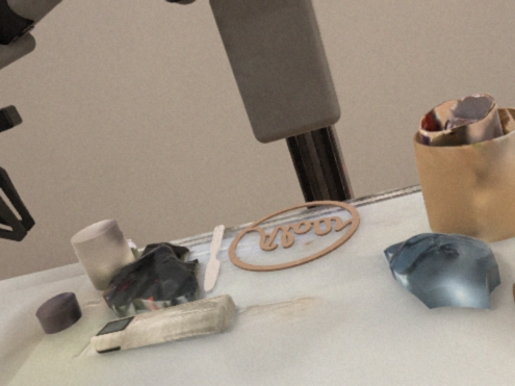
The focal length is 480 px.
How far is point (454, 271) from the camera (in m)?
0.419
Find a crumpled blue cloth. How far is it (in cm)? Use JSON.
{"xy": [474, 271], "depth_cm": 41.3}
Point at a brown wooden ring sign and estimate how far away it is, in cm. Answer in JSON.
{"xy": [337, 227], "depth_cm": 62.4}
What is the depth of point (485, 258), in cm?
42.7
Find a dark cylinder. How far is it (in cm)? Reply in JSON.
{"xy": [54, 322], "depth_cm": 61.3}
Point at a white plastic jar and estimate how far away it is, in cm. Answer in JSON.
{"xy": [111, 262], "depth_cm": 66.9}
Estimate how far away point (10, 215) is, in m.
0.549
